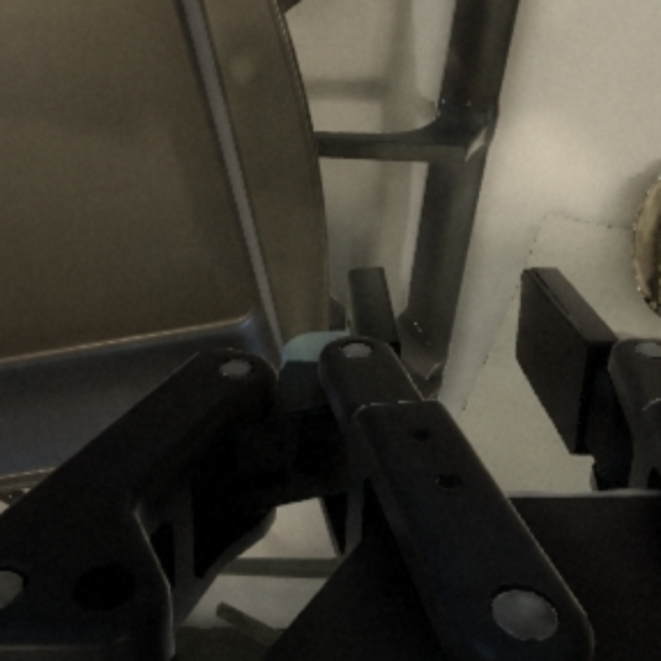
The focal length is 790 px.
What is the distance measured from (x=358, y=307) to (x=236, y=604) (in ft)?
1.26

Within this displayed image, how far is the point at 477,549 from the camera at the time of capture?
0.08m

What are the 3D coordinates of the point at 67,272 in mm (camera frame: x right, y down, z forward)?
(-94, -21, 282)

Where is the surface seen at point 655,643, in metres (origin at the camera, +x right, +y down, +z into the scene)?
(0.030, 0.028, 0.077)

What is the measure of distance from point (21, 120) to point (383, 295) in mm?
156

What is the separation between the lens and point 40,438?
11.09 inches

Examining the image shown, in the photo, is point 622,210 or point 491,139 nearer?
point 491,139

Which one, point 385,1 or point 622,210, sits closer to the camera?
point 385,1

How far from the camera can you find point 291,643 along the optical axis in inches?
3.00

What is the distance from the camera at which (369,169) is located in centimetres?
32.7

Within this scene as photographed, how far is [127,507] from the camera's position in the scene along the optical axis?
0.288ft

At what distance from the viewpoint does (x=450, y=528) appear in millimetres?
80

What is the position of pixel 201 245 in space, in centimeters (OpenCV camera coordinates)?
(-4.5, -3.0, 27.7)

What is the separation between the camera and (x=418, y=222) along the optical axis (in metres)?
0.32

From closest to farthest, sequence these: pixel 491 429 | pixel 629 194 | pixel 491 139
pixel 491 139, pixel 629 194, pixel 491 429

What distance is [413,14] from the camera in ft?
0.92

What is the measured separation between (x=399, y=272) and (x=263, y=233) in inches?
5.05

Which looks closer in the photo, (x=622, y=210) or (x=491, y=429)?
(x=622, y=210)

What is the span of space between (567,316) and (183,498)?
0.08m

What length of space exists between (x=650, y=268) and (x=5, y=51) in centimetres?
24.6

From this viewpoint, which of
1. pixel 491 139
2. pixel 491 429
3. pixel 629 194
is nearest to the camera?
pixel 491 139

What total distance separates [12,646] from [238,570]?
337 mm

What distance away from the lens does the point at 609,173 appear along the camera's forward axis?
0.991 ft
